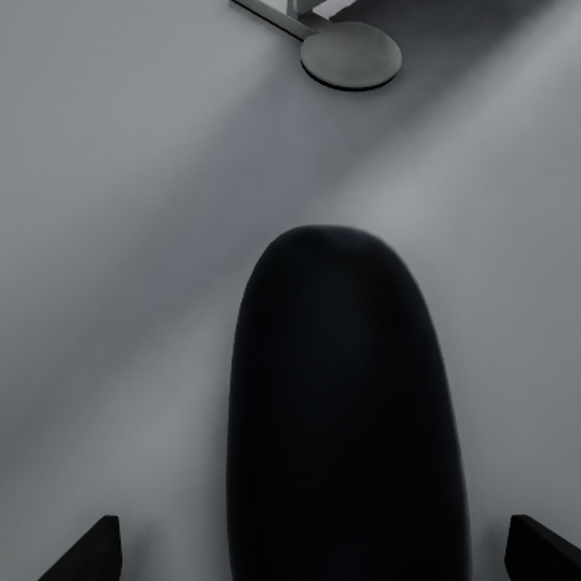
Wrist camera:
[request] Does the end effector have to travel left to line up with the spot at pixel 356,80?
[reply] No.
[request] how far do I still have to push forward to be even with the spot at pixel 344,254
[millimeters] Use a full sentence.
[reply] The forward distance from the fingertips along the gripper's axis to the spot at pixel 344,254 is 21 mm.
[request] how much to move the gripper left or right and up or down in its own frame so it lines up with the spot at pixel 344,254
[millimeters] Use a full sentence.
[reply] The sideways and vertical offset from the gripper's axis to the spot at pixel 344,254 is 9 mm to the right and 58 mm up.
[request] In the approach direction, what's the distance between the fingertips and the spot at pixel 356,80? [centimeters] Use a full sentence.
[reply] The spot at pixel 356,80 lies ahead of the gripper tips, along the gripper axis, by 11.5 cm.
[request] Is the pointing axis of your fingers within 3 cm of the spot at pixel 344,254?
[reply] No.
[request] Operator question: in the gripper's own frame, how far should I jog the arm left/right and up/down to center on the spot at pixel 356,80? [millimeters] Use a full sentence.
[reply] The sideways and vertical offset from the gripper's axis to the spot at pixel 356,80 is 33 mm to the right and 120 mm up.
